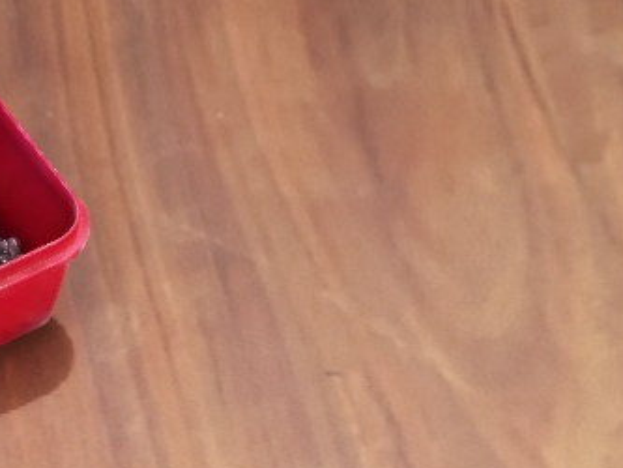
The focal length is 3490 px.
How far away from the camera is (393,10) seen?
1.32 metres

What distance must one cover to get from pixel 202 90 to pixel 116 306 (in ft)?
0.35

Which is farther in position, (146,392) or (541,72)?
(541,72)

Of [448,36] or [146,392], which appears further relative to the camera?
[448,36]

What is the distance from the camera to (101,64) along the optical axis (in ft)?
4.24

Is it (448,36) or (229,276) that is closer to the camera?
(229,276)

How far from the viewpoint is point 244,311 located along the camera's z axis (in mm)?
1222

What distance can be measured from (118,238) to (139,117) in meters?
0.06

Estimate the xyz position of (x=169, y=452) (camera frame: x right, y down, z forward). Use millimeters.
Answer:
(-48, 74, 1180)

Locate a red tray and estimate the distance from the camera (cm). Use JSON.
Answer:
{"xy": [53, 219], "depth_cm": 119.0}

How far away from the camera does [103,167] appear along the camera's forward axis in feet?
4.13

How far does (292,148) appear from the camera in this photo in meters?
1.27

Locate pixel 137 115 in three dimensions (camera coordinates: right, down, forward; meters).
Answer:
(-0.064, -0.043, 1.277)

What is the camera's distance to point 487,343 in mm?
1223

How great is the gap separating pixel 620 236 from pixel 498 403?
0.09 meters

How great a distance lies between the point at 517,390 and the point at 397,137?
0.12m

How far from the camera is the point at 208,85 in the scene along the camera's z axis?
1289mm

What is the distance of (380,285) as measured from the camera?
1235mm
